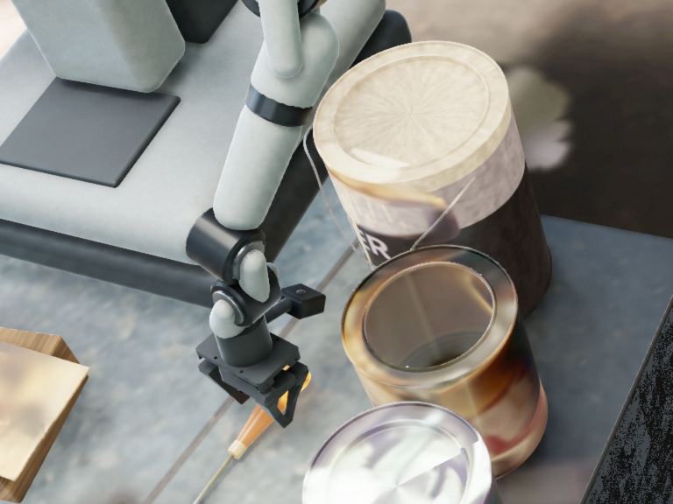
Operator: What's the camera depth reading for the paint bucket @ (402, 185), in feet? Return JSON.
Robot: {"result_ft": 4.7}
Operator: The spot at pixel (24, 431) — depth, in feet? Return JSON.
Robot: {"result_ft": 5.3}
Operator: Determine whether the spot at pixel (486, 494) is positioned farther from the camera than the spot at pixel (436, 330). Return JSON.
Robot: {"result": false}
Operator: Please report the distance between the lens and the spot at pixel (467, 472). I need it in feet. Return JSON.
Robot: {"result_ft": 4.3}
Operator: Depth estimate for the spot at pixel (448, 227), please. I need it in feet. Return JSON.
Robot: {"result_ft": 4.9}
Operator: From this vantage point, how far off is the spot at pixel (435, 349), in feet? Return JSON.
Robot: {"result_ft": 5.3}
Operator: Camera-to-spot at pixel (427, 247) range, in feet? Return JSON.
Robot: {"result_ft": 4.9}
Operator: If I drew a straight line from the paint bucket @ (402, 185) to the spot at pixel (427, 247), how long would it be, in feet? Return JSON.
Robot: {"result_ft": 0.3}
